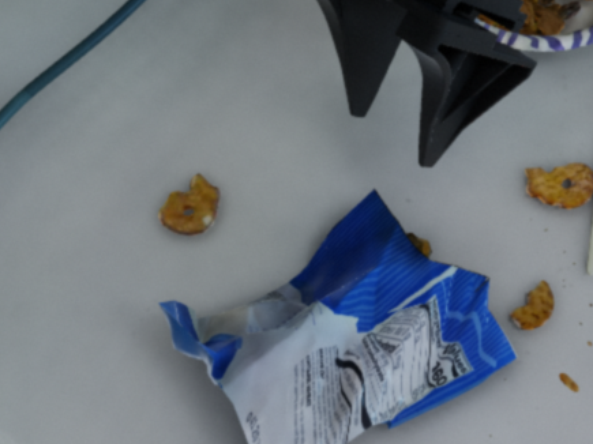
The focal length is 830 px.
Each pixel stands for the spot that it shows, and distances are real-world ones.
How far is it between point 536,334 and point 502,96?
0.140 m

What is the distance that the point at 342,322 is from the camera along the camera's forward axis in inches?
17.45

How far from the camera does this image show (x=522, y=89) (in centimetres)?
56.0

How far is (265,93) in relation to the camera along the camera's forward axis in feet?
1.904

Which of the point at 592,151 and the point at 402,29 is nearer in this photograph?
the point at 402,29

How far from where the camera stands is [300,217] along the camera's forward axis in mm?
530

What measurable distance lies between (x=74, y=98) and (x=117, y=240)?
0.412 ft

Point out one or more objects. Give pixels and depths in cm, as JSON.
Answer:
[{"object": "bran flakes", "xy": [552, 27], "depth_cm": 57.2}, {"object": "blue cracker bag", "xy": [381, 282], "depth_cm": 46.1}, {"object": "blue cable", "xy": [112, 23], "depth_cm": 56.7}]

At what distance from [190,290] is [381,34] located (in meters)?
0.192

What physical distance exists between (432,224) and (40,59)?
0.318 m

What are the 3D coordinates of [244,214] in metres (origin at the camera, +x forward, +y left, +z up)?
(0.535, 0.033, 0.005)

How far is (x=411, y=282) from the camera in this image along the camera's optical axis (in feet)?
1.499

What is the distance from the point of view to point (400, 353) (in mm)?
445

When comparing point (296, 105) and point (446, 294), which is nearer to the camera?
point (446, 294)

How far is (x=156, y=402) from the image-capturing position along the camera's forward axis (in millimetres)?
481

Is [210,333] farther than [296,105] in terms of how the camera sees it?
No

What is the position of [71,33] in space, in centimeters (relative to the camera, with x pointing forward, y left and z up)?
(62.7, 17.0, 14.3)

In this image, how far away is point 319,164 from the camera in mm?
548
